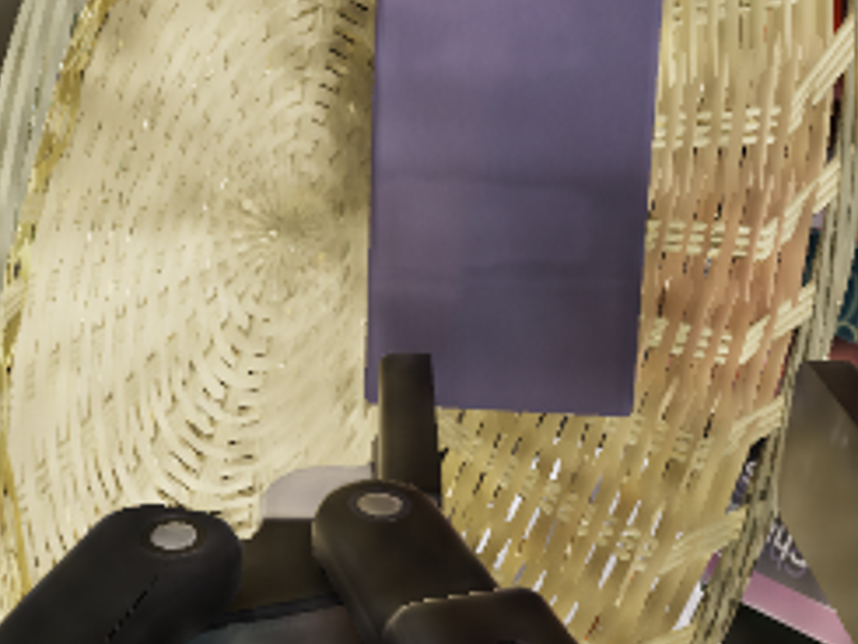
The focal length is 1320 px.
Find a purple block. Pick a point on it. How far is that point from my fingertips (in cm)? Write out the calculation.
Where the fingertips would meet: pixel (606, 419), depth ~ 16.9 cm
Purple block: pixel (565, 75), depth ~ 17.1 cm
Forward = object depth - fingertip depth = 17.1 - 16.9 = 0.2 cm
Right of the fingertips ~ -0.5 cm
Down from the fingertips ~ -4.4 cm
Total distance = sqrt(forward**2 + right**2 + down**2) = sqrt(0.2**2 + (-0.5)**2 + (-4.4)**2) = 4.4 cm
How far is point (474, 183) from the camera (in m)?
0.175
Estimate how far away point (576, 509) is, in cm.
25.3
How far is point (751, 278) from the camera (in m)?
0.249
